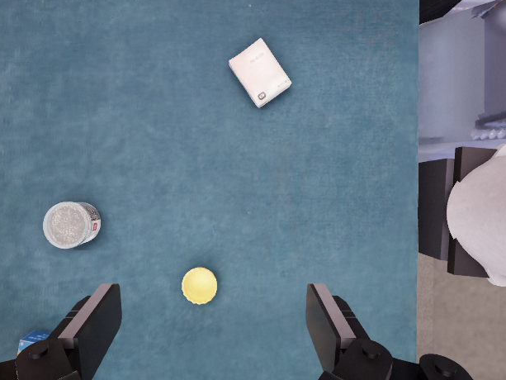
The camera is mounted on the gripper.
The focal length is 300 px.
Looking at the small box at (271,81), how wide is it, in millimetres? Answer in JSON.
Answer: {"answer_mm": 54}
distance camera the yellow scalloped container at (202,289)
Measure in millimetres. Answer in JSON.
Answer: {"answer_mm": 411}
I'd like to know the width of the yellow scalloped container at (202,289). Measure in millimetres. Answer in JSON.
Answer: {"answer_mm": 46}
